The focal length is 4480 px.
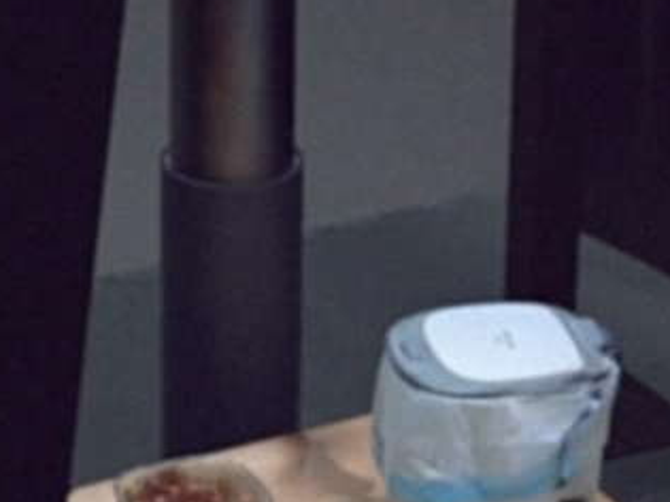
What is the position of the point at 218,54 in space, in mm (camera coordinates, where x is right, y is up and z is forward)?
(-123, 208, 4727)

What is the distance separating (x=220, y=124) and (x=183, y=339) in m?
0.26

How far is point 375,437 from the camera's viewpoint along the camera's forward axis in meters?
4.51

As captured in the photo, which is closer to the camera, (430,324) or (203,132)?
(430,324)

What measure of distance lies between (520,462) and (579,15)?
1604mm

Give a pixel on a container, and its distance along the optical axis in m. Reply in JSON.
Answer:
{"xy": [241, 486], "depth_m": 4.458}

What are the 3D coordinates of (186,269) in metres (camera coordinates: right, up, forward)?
(-0.161, -0.020, 4.841)

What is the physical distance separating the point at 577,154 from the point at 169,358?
1.19m

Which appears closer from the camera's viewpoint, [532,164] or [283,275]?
[283,275]

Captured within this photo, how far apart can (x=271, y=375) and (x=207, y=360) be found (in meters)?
0.07

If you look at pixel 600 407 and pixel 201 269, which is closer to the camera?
pixel 600 407

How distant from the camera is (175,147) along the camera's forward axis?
4.81 m

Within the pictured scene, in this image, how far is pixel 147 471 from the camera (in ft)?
14.62

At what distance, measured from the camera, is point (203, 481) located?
14.504 ft

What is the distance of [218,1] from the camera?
4701 mm

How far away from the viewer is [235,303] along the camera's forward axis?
4841 millimetres

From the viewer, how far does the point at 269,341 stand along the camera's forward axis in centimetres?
487.5

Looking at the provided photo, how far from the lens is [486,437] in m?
4.36
